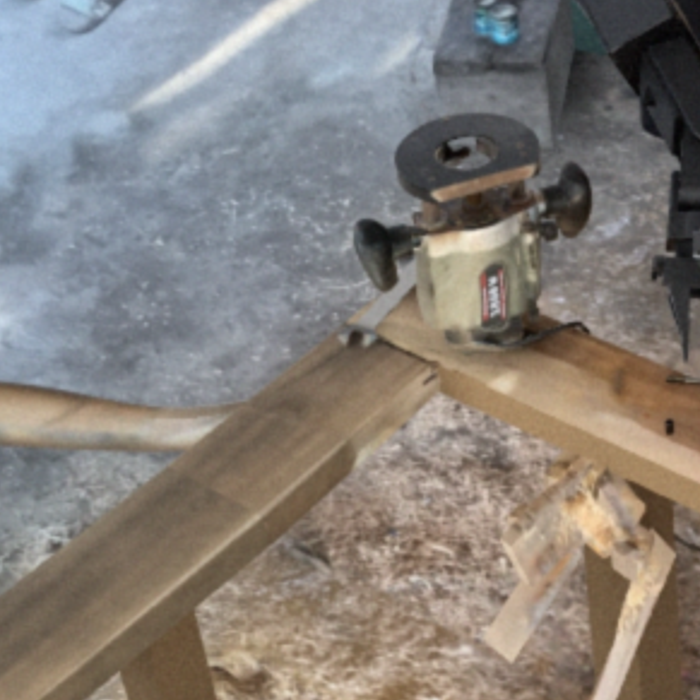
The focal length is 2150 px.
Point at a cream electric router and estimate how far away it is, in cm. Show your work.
Pixel: (489, 268)
Edges: (423, 315), (529, 126)
Size in the image = sqrt((529 - 423)**2 + (315 - 126)**2) = 217 px
True size ~ 24.2 cm
Depth = focal length * true size / size in the image = 2150 * 24.2 / 217 = 239.8 cm
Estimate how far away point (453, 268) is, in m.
2.346
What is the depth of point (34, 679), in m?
2.125
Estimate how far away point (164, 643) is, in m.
2.280
